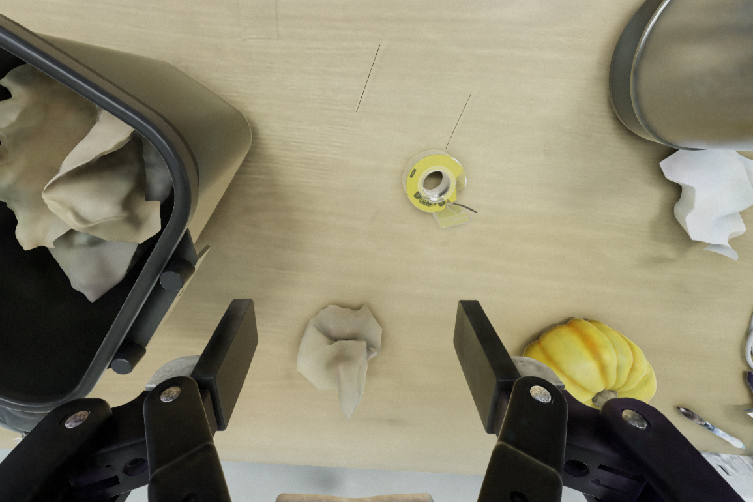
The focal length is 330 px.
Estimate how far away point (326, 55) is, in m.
0.27
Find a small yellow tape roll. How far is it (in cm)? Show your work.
Pixel: (411, 176)
Edges: (425, 150), (448, 227)
Size in the image = sqrt((448 - 425)^2 + (227 - 150)^2) = 80 px
Physical size ≈ 7.4 cm
Depth = focal length * physical size / size in the image = 330 * 7.4 / 80 = 30.5 cm
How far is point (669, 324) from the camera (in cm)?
38.4
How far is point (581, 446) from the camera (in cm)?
7.5
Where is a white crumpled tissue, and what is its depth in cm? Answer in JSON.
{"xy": [709, 206], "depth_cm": 30.2}
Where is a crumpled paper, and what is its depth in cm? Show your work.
Pixel: (342, 359)
Edges: (301, 340), (367, 367)
Size in the image = sqrt((367 - 301)^2 + (367 - 340)^2) = 71 px
Physical size ≈ 7.6 cm
Depth = focal length * physical size / size in the image = 330 * 7.6 / 71 = 35.3 cm
